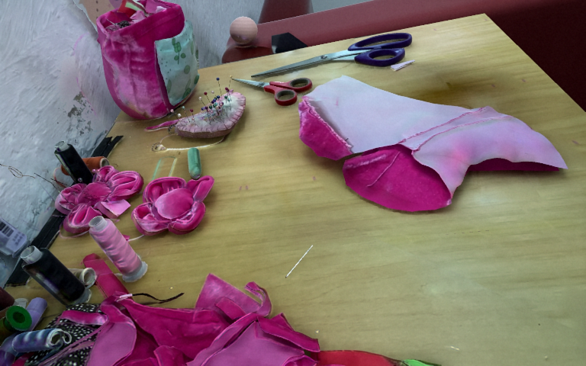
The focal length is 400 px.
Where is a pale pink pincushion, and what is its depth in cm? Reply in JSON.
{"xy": [205, 126], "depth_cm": 48.3}
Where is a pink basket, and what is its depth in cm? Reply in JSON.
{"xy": [136, 59], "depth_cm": 48.9}
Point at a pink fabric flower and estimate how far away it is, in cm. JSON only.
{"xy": [168, 194], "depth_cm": 39.7}
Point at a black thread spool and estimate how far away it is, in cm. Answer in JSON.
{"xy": [74, 291], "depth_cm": 32.8}
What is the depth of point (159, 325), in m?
0.286
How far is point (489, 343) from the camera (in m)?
0.244
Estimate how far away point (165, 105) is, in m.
0.554
